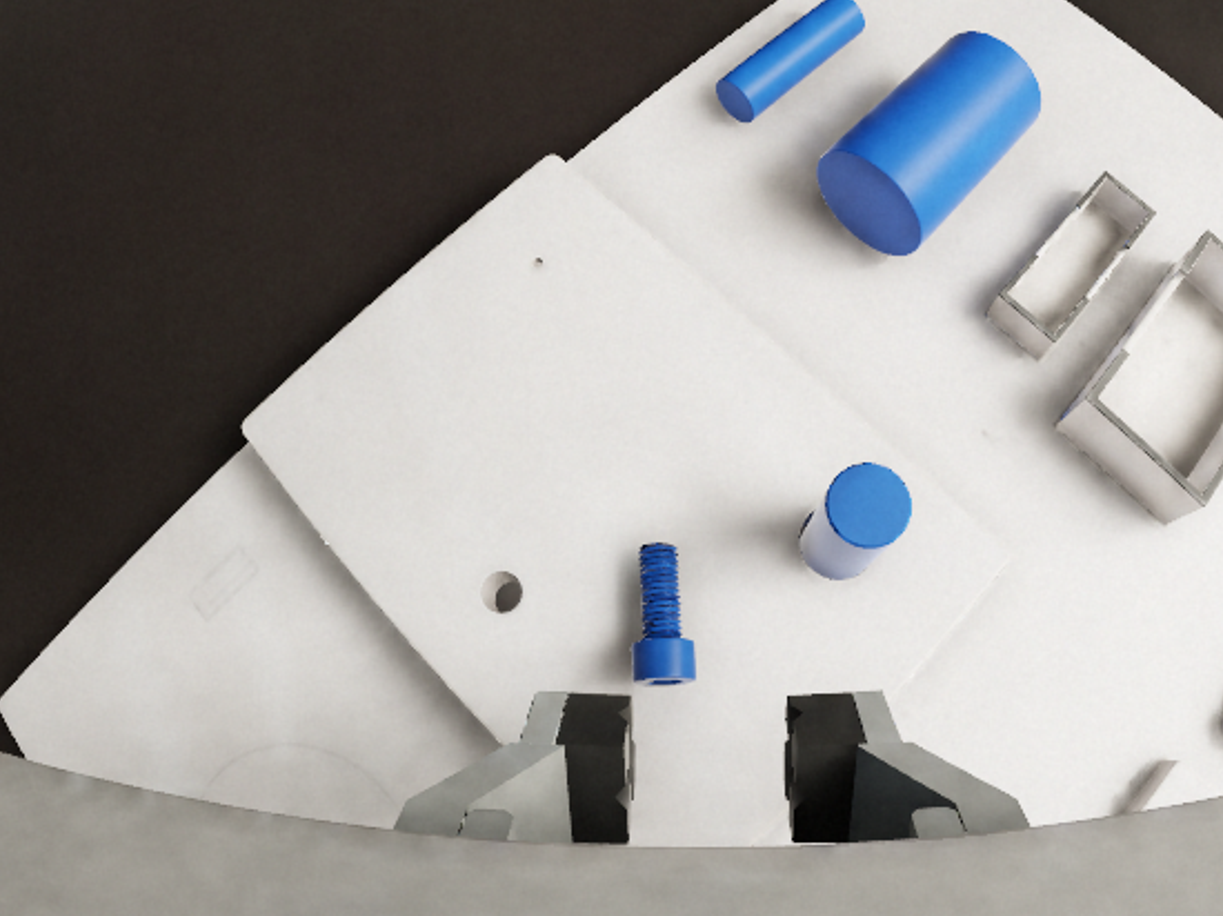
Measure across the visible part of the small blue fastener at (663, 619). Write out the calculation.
True size ~ 3.0 cm
Endpoints: (663, 542), (663, 687)
Apparent size = 687 - 542 = 145 px
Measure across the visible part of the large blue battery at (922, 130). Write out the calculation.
True size ~ 3.2 cm
Endpoints: (887, 95), (978, 186)
Apparent size = sqrt((978 - 887)**2 + (186 - 95)**2) = 129 px
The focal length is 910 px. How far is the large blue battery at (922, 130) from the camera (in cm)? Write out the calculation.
Distance = focal length * true size / apparent size = 910 * 3.2 / 129 = 22.6 cm
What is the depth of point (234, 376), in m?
0.23
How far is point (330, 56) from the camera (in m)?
0.27
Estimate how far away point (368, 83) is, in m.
0.26
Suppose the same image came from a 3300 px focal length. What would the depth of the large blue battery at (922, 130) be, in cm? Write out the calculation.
Distance = focal length * true size / apparent size = 3300 * 3.2 / 129 = 81.9 cm
